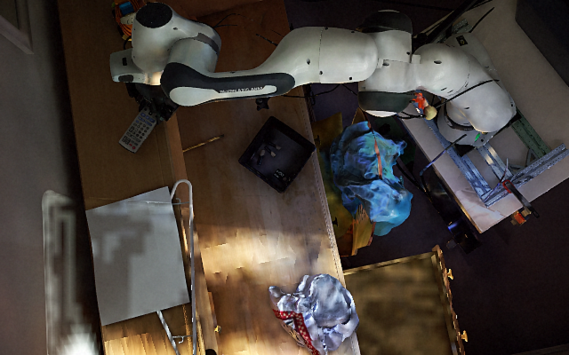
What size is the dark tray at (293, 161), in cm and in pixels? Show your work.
Physical size: about 17.5 cm
Edge pixels: (259, 178), (295, 130)
Size in the image = sqrt((295 - 259)^2 + (178 - 130)^2) = 60 px
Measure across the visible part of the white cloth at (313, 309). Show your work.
Physical size: about 22.0 cm
Edge pixels: (303, 276), (327, 352)
Size in the image = sqrt((327 - 303)^2 + (352 - 276)^2) = 80 px
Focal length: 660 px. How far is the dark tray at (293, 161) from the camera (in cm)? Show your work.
Distance = focal length * physical size / size in the image = 660 * 17.5 / 60 = 192.5 cm
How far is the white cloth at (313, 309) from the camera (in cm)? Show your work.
Distance = focal length * physical size / size in the image = 660 * 22.0 / 80 = 181.5 cm
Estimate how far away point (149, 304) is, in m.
1.526
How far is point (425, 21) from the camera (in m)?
2.822
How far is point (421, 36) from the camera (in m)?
1.751
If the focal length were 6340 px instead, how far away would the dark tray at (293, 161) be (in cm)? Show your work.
Distance = focal length * physical size / size in the image = 6340 * 17.5 / 60 = 1849.2 cm
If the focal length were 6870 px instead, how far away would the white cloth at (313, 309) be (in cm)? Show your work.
Distance = focal length * physical size / size in the image = 6870 * 22.0 / 80 = 1889.2 cm
